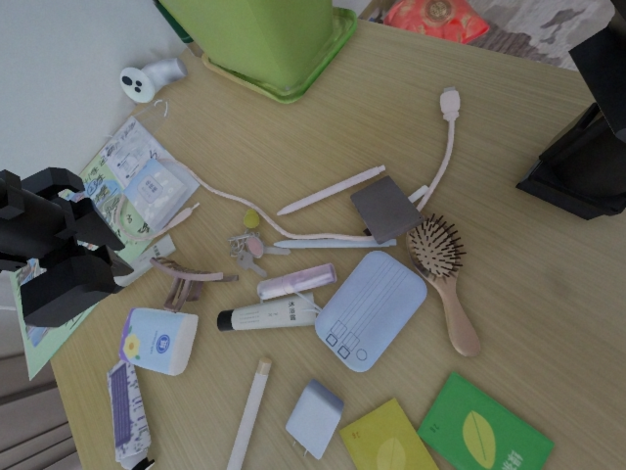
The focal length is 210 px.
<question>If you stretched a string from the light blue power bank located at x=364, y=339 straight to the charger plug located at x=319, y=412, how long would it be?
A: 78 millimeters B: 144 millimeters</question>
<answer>A</answer>
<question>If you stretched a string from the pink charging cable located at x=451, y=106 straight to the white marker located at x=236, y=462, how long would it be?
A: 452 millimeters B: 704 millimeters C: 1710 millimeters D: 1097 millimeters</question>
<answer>A</answer>
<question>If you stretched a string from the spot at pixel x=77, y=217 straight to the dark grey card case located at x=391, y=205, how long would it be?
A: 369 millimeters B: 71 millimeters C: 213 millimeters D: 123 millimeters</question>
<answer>A</answer>
